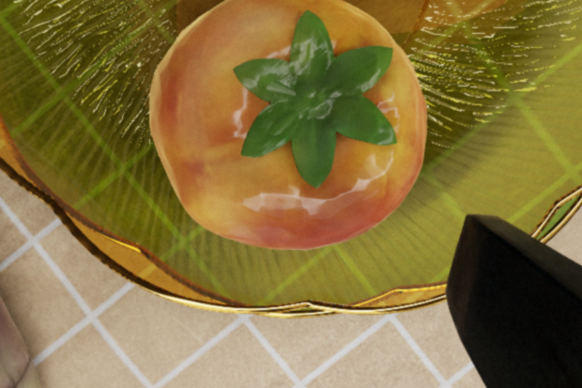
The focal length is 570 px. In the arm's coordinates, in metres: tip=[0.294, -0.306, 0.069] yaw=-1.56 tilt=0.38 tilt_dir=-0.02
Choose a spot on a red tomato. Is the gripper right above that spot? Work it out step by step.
Red tomato: at (260, 84)
Spot straight below the gripper: (217, 220)
Error right in the image: about 0.010 m
Error up in the image: about 0.037 m
Image right, in the arm's axes = (cos(yaw), sin(yaw)) = (cos(-1.56), sin(-1.56)) = (0.011, -1.000)
Image up, in the arm's axes = (-sin(yaw), cos(yaw)) = (1.000, 0.011)
Move = error right * image right + error up * image up = 0.010 * (0.011, -1.000) + 0.037 * (1.000, 0.011) = (0.037, -0.010) m
Target = tip + move = (0.294, -0.306) + (0.037, -0.010) = (0.331, -0.316) m
Distance to move = sqrt(0.037^2 + (-0.010)^2) = 0.038 m
Lined up (within 0.02 m)? 0.038 >= 0.02, so no
